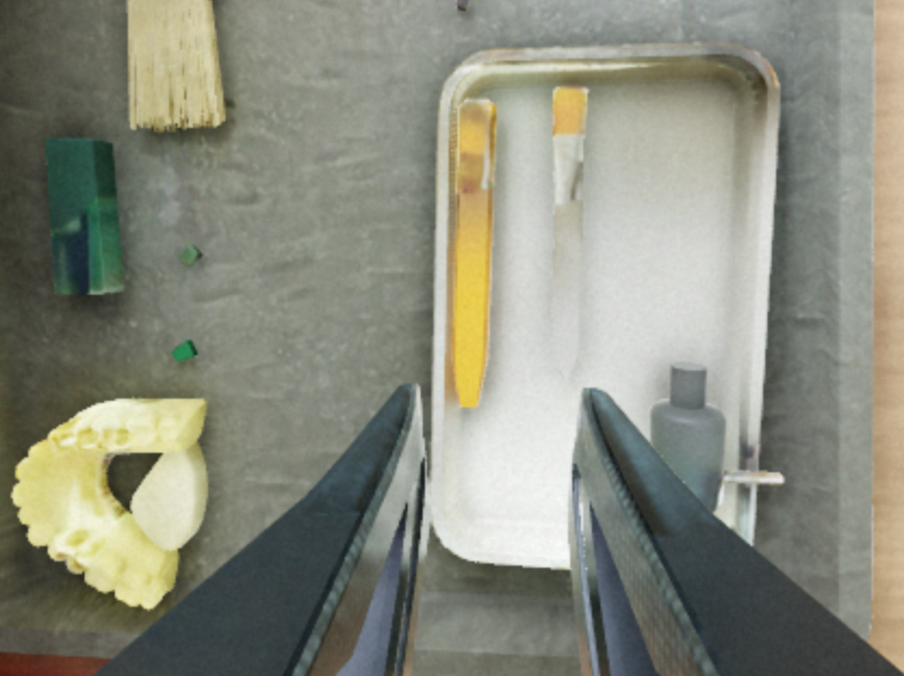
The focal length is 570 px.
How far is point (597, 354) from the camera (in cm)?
17.5
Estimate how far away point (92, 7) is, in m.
0.187
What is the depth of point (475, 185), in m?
0.167
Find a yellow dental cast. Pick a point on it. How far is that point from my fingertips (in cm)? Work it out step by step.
Where the fingertips would meet: at (495, 418), depth ≈ 9.9 cm
Yellow dental cast: at (105, 531), depth ≈ 18.5 cm
Ahead = object depth - fingertip depth = 18.5 - 9.9 = 8.6 cm
Right of the fingertips ≈ -12.4 cm
Down from the fingertips ≈ 6.1 cm
Total distance = √(ahead² + right² + down²) = √(8.6² + (-12.4)² + 6.1²) = 16.3 cm
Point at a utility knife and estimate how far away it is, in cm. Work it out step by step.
Position in the image: (473, 237)
Opposite edges: (468, 407), (477, 100)
Size in pixels = √((477 - 468)² + (407 - 100)²) = 307 px
Actual size ≈ 9.1 cm
Depth = focal length · actual size / size in pixels = 570 · 9.1 / 307 = 16.9 cm
